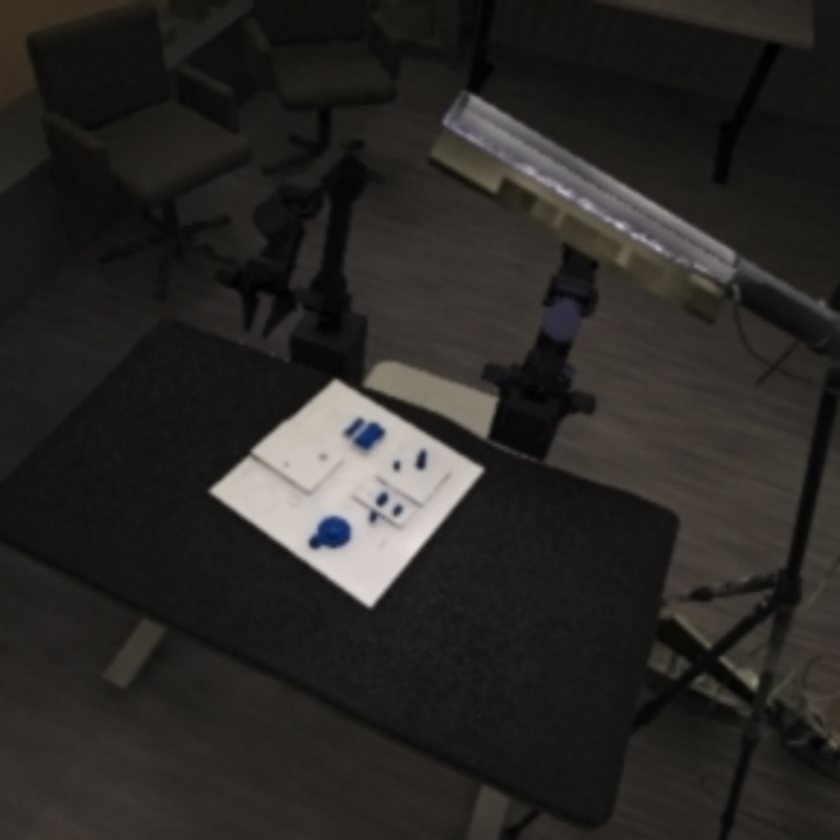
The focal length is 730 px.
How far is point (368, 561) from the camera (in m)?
1.319
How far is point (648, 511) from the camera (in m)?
1.449
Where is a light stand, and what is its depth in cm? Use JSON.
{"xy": [625, 211], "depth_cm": 79.1}
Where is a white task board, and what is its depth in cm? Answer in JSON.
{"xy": [275, 488], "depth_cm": 140.4}
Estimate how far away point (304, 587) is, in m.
1.282
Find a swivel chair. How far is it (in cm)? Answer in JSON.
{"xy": [129, 164], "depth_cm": 251.0}
